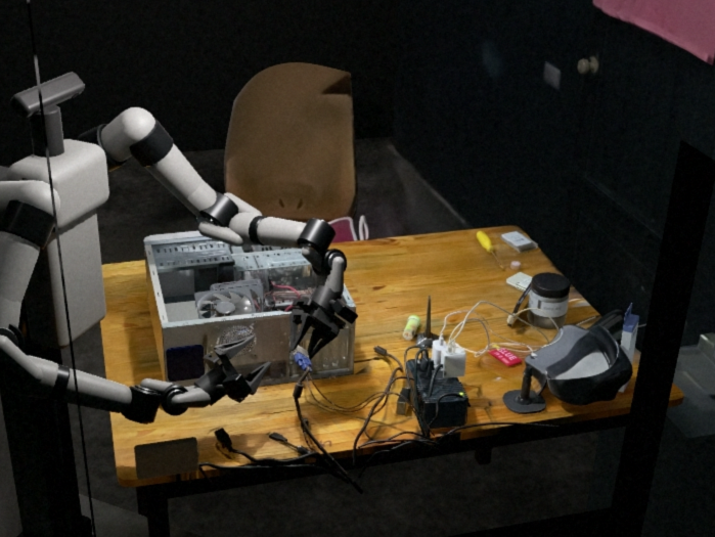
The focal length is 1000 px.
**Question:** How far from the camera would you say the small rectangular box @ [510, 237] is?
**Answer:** About 2.84m.

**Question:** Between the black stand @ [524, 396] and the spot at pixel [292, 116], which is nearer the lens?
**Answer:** The black stand @ [524, 396] is nearer the lens.

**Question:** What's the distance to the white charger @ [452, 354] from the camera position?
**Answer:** That's 2.09m.

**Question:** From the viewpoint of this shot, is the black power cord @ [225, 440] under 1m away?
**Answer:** no

